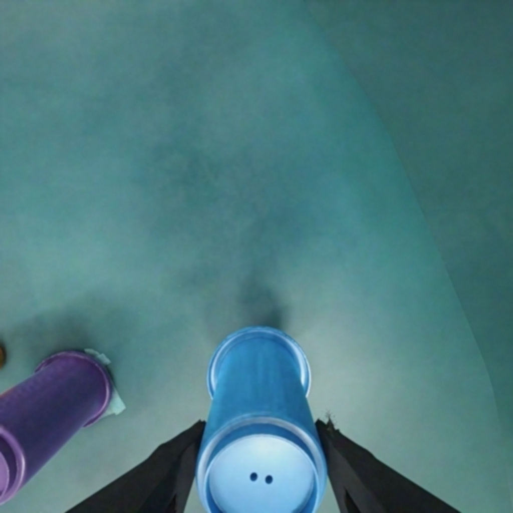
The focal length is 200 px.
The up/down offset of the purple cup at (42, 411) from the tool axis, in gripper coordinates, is 2.1cm down.
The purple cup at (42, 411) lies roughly 15.8cm from the fingertips.
